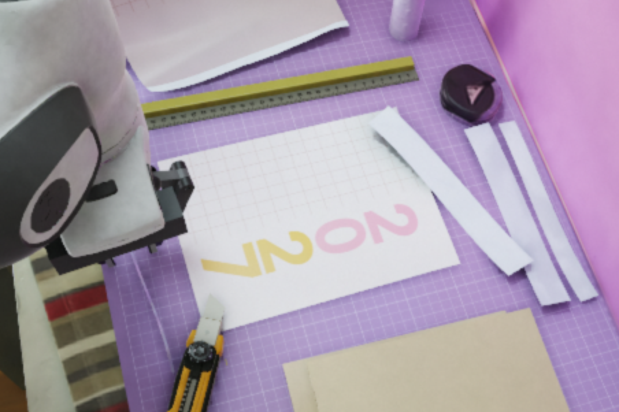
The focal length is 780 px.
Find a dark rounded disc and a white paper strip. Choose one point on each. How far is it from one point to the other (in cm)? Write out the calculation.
Dark rounded disc: pixel (479, 89), depth ≈ 81.8 cm
White paper strip: pixel (582, 285), depth ≈ 75.5 cm
Difference in the image plane ≈ 22.3 cm
Depth difference = 81.8 - 75.5 = 6.3 cm
Straight-line distance = sqrt(difference in the image plane^2 + depth difference^2) = sqrt(22.3^2 + 6.3^2) = 23.2 cm
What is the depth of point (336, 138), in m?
0.792
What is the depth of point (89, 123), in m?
0.423
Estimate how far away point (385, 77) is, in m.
0.833
